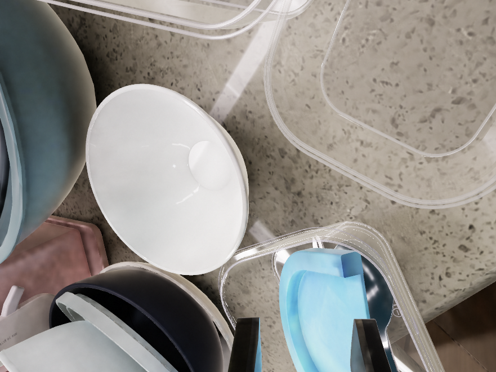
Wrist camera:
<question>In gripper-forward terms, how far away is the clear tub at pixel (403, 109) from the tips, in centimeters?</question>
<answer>Approximately 12.7 centimeters</answer>
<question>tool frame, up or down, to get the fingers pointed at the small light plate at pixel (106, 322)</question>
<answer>Down</answer>
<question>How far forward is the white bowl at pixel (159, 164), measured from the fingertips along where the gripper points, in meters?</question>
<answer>Approximately 0.180 meters</answer>
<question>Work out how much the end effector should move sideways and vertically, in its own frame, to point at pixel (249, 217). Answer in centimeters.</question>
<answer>3.7 centimeters to the left, 3.4 centimeters down</answer>
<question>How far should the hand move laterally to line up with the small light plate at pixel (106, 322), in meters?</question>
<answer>0.132 meters to the left</answer>
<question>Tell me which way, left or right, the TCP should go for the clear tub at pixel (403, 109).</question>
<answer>Right</answer>
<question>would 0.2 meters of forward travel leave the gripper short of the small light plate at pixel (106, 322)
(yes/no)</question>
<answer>No</answer>
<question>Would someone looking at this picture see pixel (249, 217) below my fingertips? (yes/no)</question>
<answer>No</answer>
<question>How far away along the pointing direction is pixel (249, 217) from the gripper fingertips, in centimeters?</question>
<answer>Approximately 17.1 centimeters</answer>
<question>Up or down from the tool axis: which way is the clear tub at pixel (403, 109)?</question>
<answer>Up</answer>
